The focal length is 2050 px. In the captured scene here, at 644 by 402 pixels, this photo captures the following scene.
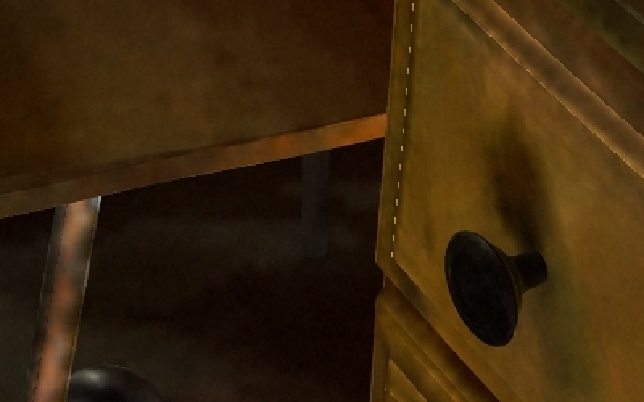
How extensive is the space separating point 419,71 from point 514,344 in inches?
3.16

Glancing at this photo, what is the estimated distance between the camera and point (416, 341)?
24.90 inches

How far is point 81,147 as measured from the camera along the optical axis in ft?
2.365

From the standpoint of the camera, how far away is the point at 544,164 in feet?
1.709

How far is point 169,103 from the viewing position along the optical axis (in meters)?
0.744

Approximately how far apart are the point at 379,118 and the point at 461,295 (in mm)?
209

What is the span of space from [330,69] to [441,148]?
0.200 m

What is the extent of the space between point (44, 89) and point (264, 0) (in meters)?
0.101

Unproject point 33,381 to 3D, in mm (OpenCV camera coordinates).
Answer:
(-108, 68, 770)

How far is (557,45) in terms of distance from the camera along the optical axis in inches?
19.99

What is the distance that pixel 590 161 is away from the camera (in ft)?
1.645

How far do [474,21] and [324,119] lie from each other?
0.210 meters

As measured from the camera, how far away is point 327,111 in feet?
2.431

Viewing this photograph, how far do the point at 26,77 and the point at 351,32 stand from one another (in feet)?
0.407

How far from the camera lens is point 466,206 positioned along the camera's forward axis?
56.5 cm

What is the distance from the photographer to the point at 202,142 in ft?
2.379

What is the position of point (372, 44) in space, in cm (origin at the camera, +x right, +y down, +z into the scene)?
(1.9, -5.9, 77.6)

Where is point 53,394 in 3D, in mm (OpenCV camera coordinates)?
(-100, 73, 770)
